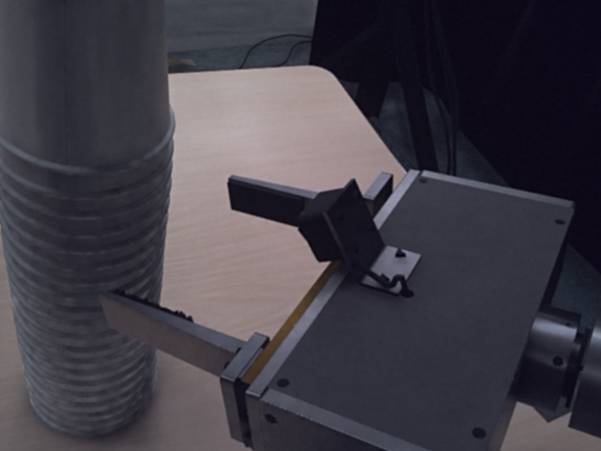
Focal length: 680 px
Prompt: Need depth of the point at (367, 109) from the camera.
1. 350.5 centimeters
2. 207.0 centimeters
Response: 2

Prompt: Estimate the extra distance from the camera to the point at (193, 425) compared with the point at (17, 263).
1. 22.7 centimeters
2. 12.6 centimeters
Response: 2

Prompt: How far is the point at (114, 7) to the point at (495, 325)?
1. 19.1 centimeters
2. 27.9 centimeters
3. 13.0 centimeters
Response: 1

Prompt: Which object lies further away from the lens, the point at (321, 407) or the point at (481, 228)?
1. the point at (321, 407)
2. the point at (481, 228)
Response: 2

Prompt: Estimate the distance that separates the point at (17, 263) and the point at (321, 407).
1. 9.3 centimeters
2. 19.8 centimeters
3. 6.4 centimeters
4. 13.6 centimeters
Response: 2

Prompt: Need depth of the point at (114, 7) from the camera.
1. 12.4 centimeters
2. 26.1 centimeters
3. 5.9 centimeters
Response: 2

Prompt: Let me know the depth of the point at (495, 325).
1. 54.4 centimeters
2. 37.5 centimeters
3. 79.0 centimeters
4. 25.8 centimeters
Response: 4

Prompt: How far does the point at (193, 425) sit from the point at (367, 109)?
1. 169.2 centimeters
2. 91.3 centimeters
3. 581.1 centimeters
4. 313.5 centimeters
Response: 1

